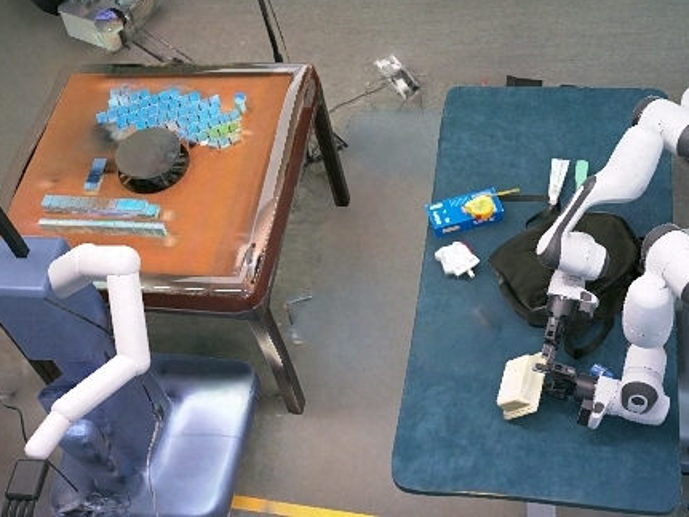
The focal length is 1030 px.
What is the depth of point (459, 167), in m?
3.250
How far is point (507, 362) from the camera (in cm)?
274.7
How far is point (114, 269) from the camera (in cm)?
254.0
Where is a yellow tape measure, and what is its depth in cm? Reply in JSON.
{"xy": [485, 205], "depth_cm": 303.4}
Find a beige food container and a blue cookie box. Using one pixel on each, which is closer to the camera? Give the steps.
Beige food container: at (518, 402), depth ~ 262.1 cm
Blue cookie box: at (443, 213), depth ~ 308.1 cm
Depths: 262.1 < 308.1
Closer: beige food container
